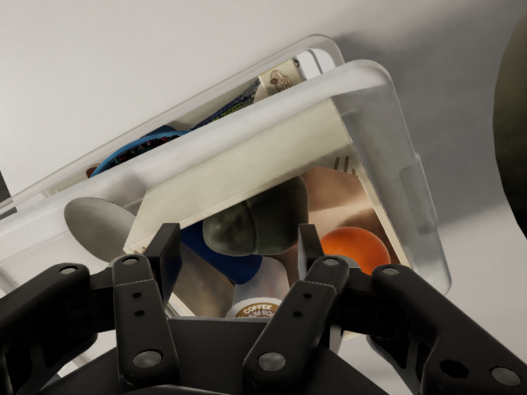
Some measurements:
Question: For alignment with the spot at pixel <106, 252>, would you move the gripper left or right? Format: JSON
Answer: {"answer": "left"}

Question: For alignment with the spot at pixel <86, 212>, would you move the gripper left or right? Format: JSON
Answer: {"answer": "left"}

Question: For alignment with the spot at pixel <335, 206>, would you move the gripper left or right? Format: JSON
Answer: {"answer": "right"}

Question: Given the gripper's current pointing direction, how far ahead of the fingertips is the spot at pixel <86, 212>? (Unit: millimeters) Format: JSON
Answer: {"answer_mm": 81}

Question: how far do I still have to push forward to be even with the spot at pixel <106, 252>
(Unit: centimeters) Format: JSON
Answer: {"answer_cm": 9.8}

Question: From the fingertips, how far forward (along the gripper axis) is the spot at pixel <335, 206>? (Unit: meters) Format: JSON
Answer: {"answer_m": 0.093}

